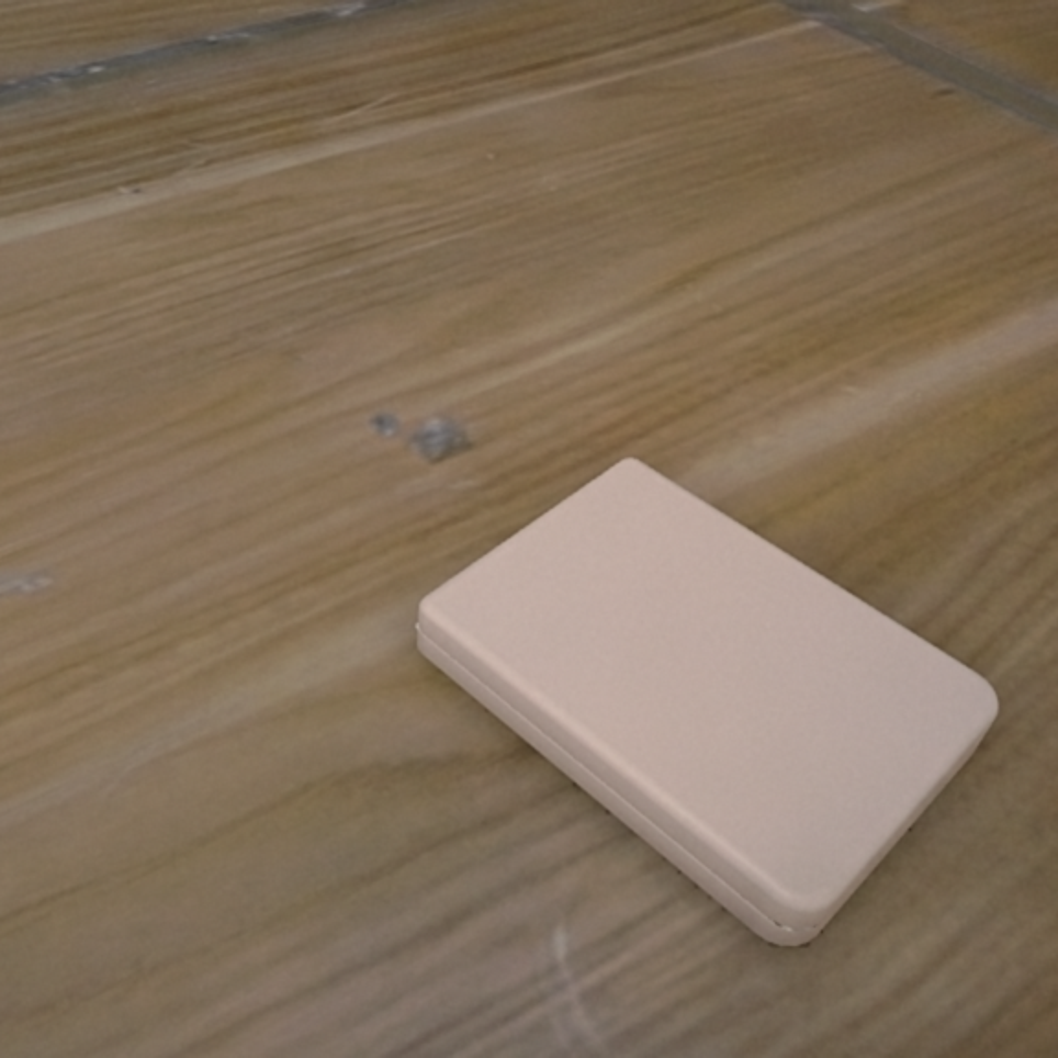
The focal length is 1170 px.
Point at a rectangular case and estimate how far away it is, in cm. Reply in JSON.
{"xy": [730, 765], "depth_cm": 18.6}
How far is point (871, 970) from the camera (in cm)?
17.7
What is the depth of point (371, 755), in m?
0.202
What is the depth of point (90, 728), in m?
0.205
